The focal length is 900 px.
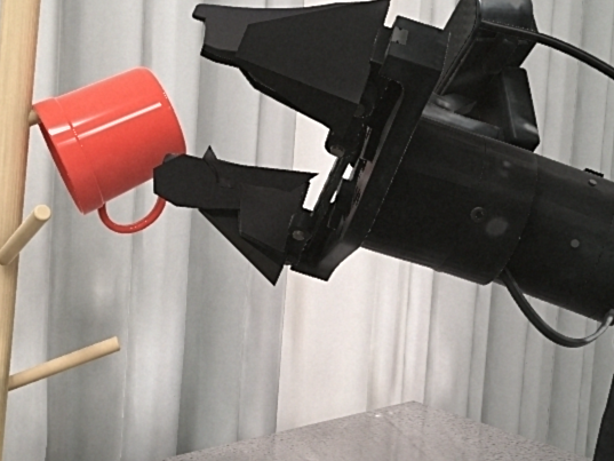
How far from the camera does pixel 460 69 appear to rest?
39.4 centimetres

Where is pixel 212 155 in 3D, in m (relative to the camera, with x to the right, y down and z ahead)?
(-0.045, -0.036, 0.425)

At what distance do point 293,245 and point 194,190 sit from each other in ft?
0.171

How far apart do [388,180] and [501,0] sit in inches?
3.95

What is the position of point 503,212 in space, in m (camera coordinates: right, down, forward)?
(0.074, -0.007, 0.348)

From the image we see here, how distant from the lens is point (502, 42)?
14.71 inches

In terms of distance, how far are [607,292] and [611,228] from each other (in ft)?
0.084

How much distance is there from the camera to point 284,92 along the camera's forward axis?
316 mm

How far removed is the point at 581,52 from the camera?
1.187 ft

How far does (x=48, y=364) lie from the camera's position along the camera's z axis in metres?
0.537

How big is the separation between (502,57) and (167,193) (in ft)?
0.519

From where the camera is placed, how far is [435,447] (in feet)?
3.063

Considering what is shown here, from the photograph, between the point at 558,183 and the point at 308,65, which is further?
the point at 558,183

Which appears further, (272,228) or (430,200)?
(272,228)

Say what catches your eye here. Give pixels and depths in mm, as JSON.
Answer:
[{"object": "red cup", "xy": [128, 108], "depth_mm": 514}]

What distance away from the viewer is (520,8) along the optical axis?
0.378 meters

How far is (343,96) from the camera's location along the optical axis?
0.984ft

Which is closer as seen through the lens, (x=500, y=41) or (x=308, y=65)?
(x=308, y=65)
